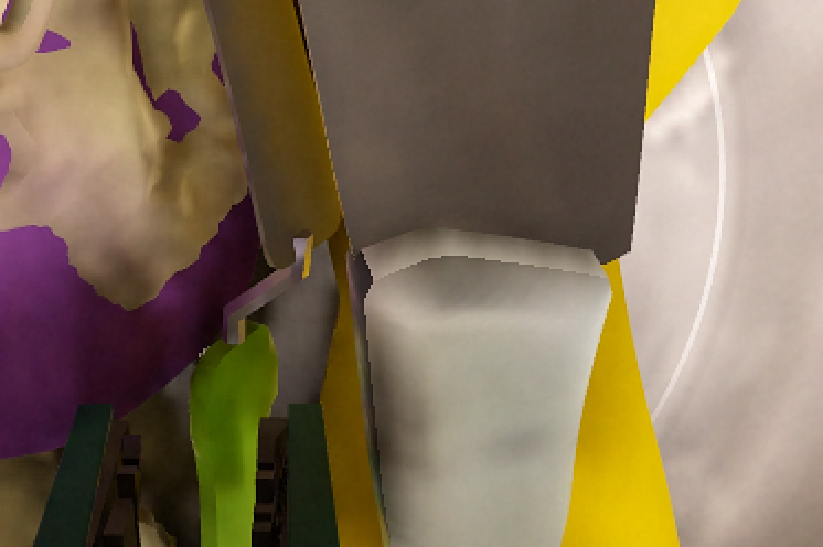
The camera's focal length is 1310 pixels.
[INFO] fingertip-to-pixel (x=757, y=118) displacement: right 8 cm, up 2 cm and forward 6 cm
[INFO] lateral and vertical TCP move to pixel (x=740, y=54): right 8 cm and up 3 cm
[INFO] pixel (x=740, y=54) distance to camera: 20 cm
